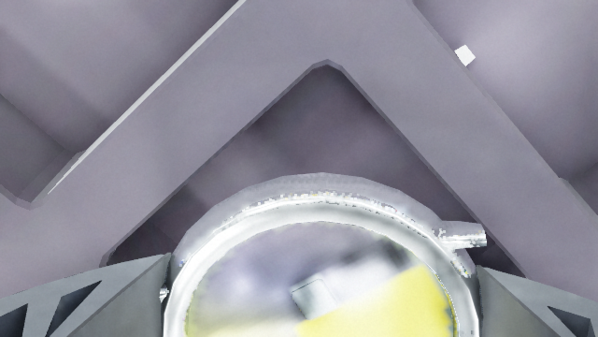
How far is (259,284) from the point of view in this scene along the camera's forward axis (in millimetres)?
115

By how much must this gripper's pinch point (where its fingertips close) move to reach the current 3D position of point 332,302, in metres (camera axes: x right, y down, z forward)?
(0.002, -0.004, -0.006)

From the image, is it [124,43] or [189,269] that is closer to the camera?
[189,269]

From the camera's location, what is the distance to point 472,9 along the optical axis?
141mm

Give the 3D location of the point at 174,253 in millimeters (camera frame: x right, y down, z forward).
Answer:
(-21, 14, 116)

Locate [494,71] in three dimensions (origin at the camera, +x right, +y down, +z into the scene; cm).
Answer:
(4.0, -2.0, 14.5)

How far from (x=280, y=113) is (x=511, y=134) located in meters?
0.050

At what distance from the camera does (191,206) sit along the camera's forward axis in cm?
15.7

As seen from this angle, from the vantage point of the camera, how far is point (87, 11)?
143 millimetres

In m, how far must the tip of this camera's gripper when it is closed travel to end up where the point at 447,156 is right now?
0.036

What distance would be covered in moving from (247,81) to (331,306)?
0.040m

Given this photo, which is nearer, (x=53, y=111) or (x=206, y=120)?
(x=206, y=120)

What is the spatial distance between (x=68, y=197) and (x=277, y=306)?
43 mm

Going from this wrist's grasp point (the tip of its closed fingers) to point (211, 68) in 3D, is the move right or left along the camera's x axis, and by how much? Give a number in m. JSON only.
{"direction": "left", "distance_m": 0.018}

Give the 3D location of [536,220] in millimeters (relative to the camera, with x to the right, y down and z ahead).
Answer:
(42, 9, 125)

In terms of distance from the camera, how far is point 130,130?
122mm

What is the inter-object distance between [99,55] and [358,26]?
0.196 ft

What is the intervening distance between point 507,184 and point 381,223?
29 mm

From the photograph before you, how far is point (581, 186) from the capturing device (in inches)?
5.83

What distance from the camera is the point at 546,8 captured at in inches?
5.52

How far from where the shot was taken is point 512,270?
146mm

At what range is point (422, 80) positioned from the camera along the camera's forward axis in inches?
4.61

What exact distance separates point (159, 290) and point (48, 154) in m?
0.050

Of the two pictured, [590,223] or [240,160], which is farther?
[240,160]
